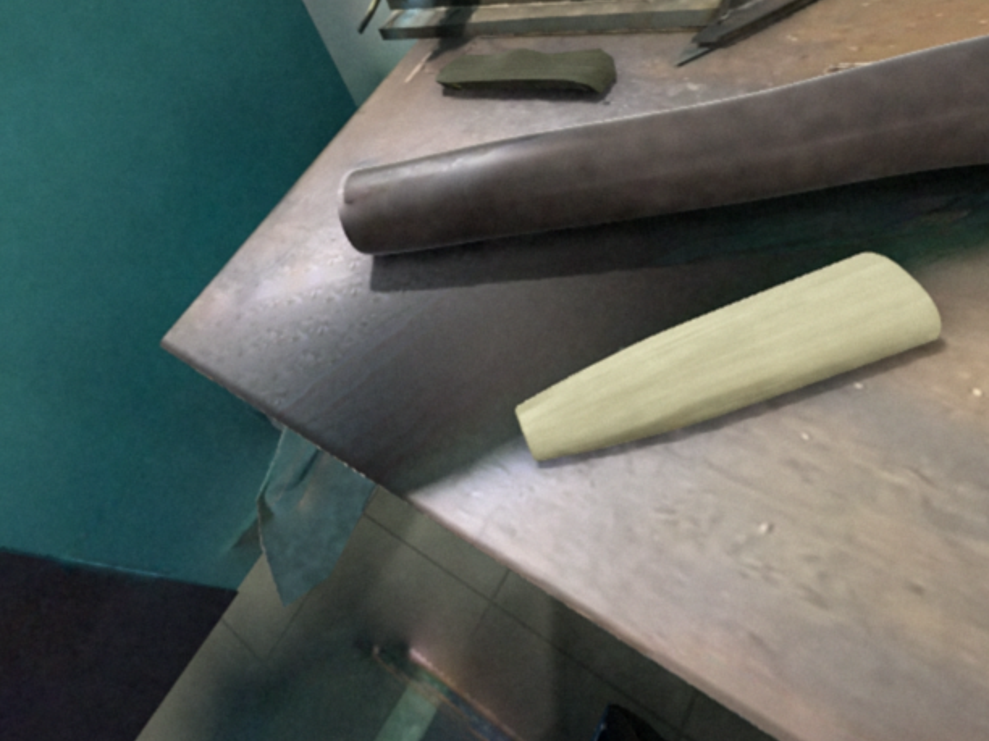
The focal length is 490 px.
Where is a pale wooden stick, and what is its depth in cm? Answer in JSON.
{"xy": [828, 320], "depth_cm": 10.6}
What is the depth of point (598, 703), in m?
0.679
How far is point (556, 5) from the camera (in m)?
0.209
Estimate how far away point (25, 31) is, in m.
0.458
